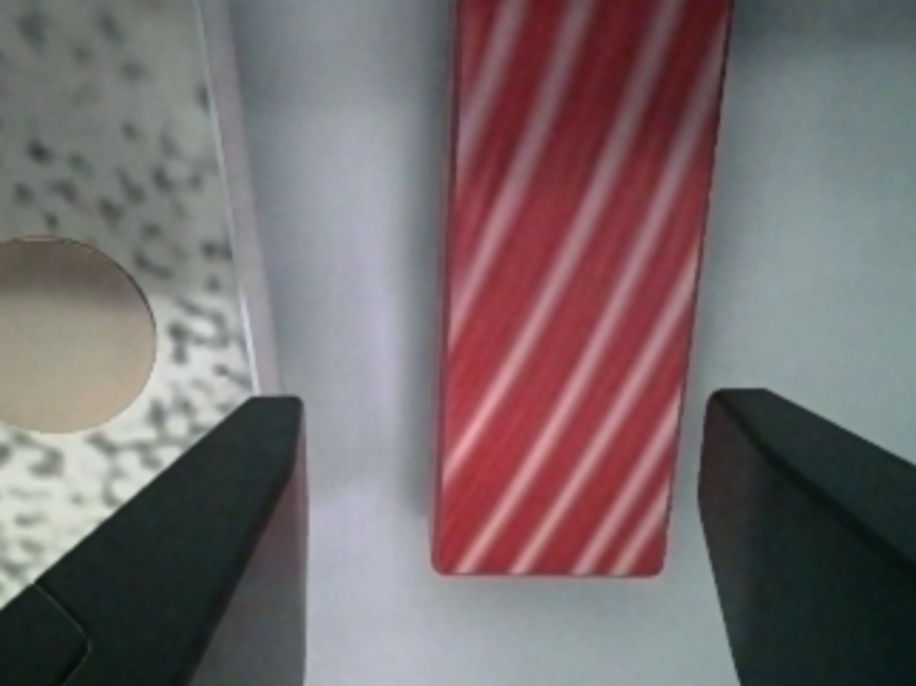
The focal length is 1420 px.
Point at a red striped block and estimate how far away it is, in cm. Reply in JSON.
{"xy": [579, 49], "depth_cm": 12.9}
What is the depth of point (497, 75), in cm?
13.0
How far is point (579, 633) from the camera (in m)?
0.169
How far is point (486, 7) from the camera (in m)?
0.127
